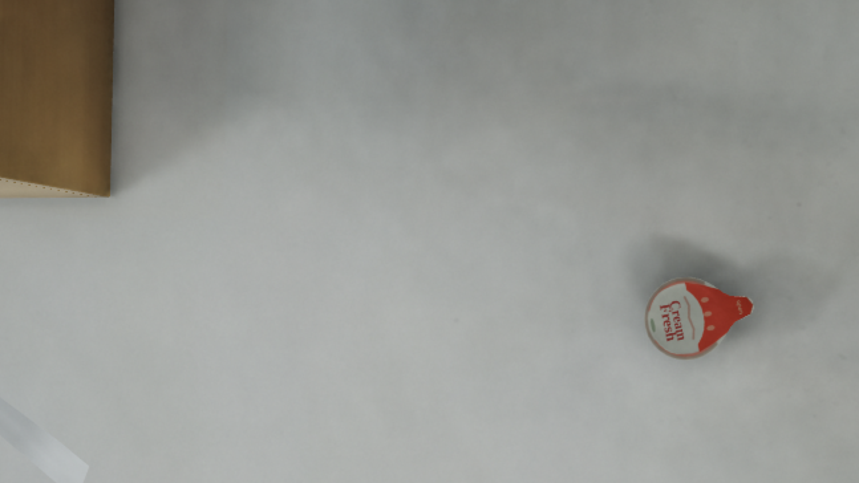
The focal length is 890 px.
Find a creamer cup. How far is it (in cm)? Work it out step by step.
Location: (673, 329)
Edges: (657, 347), (716, 288)
Size in pixels = √((716 − 657)² + (347 − 288)²) = 83 px
True size ≈ 3.5 cm
Distance = focal length × true size ÷ size in pixels = 890 × 3.5 ÷ 83 = 37.5 cm
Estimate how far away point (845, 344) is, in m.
0.385
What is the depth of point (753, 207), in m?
0.395
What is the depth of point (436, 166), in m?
0.437
